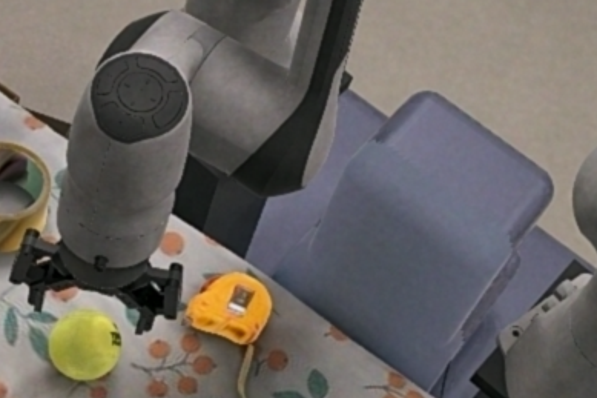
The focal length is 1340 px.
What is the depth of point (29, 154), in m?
1.330
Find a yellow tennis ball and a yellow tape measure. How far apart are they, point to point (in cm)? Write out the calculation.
Yellow tennis ball: at (97, 335), depth ≈ 124.2 cm
Yellow tape measure: at (230, 311), depth ≈ 133.3 cm
Gap across the image ≈ 11.4 cm
Depth gap = 133.3 − 124.2 = 9.1 cm
Distance = √(gap across the image² + depth gap²) = √(11.4² + 9.1²) = 14.6 cm
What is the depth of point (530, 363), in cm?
136.5
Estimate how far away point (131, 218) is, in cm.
102.4
